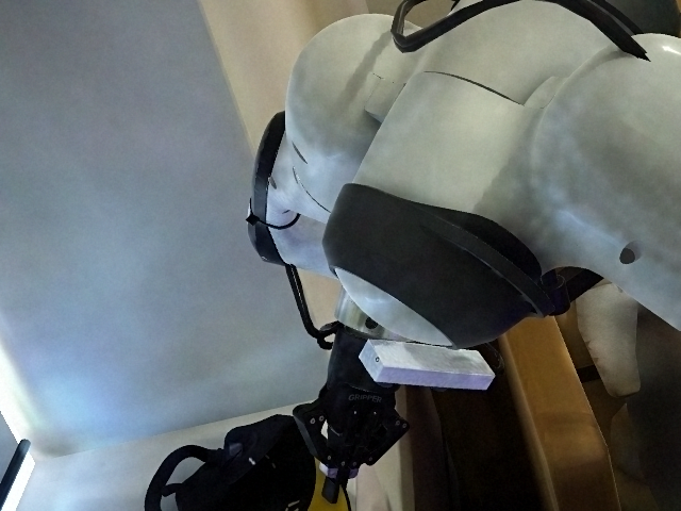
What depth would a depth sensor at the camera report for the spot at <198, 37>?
106.5 cm.

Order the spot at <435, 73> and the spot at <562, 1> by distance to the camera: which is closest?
The spot at <562, 1>.

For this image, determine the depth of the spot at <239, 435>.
116.8 cm.

